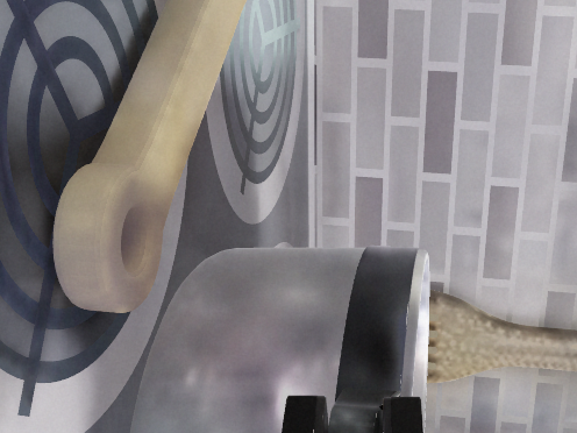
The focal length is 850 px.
Tell me how far into the scene the wooden utensil located at x=490, y=336 sits, measured from the camera. It's 0.363 m away.
Please tell me the depth of pixel x=18, y=283 as seen from the camera. Close to 0.144 m.
Say the depth of pixel x=214, y=19. Roughly 0.198 m from the viewpoint.
Q: distance between the wooden utensil located at x=490, y=336 and pixel x=182, y=41? It's about 0.227 m.
Are the camera and pixel x=277, y=327 separated by more than 0.4 m? True or false? false
Tell me the distance from the viewpoint to pixel x=290, y=277. It's about 0.195 m away.
